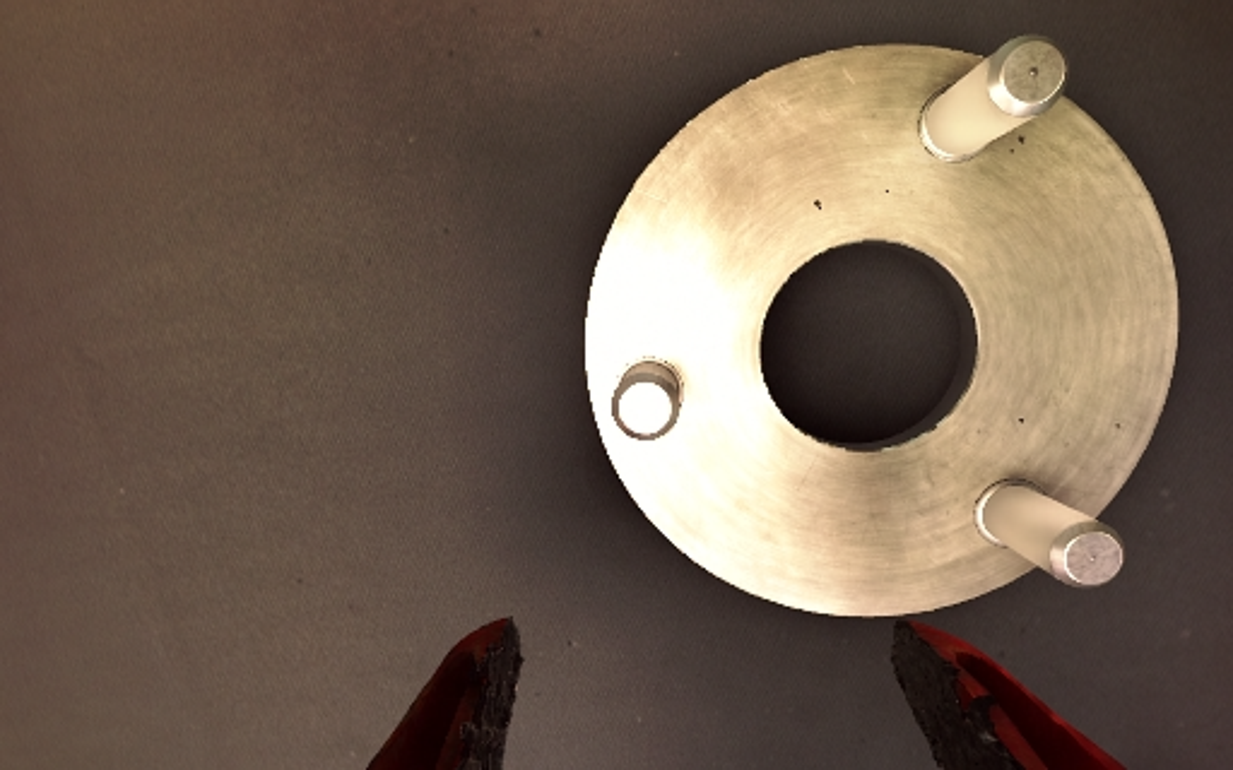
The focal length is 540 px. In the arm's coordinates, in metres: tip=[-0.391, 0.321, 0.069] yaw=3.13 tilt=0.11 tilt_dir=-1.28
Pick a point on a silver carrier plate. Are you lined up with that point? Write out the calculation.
Silver carrier plate: pixel (786, 155)
Going straight down, the gripper lands at: (690, 545)
Offset right in the picture ≈ 0.025 m
Offset up in the picture ≈ 0.095 m
Picture right, in the arm's axes = (cos(yaw), sin(yaw)) = (cos(3.13), sin(3.13)) = (-1.000, 0.012)
Picture up, in the arm's axes = (-sin(yaw), cos(yaw)) = (-0.012, -1.000)
Move = offset right × picture right + offset up × picture up = 0.025 × (-1.000, 0.012) + 0.095 × (-0.012, -1.000) = (-0.026, -0.095) m
New position = tip + move = (-0.391, 0.321) + (-0.026, -0.095) = (-0.417, 0.226) m
Length of the move = √((-0.026)² + (-0.095)²) = 0.098 m
Lined up (within 0.02 m)? 0.098 ≥ 0.02, so no
